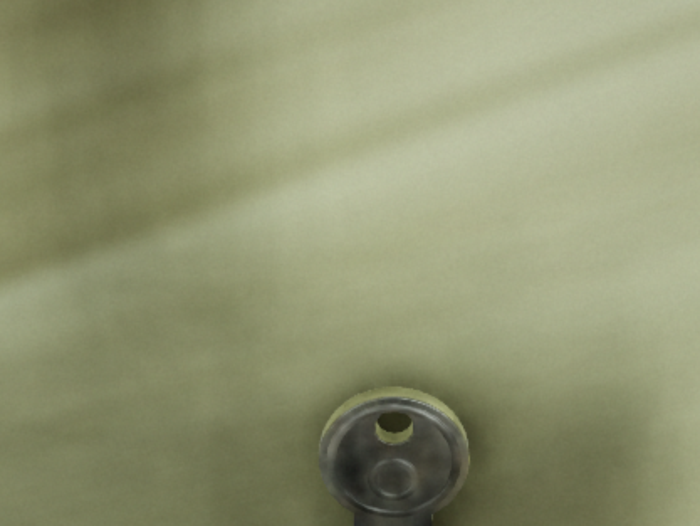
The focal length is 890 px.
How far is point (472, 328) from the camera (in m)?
0.094
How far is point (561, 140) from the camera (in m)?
0.087
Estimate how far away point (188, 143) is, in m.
0.087
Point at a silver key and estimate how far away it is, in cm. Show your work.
Pixel: (412, 466)
Opposite edges: (320, 476), (466, 476)
Size in the image = 466 - 320 = 146 px
Actual size ≈ 1.6 cm
Depth = focal length * actual size / size in the image = 890 * 1.6 / 146 = 9.8 cm
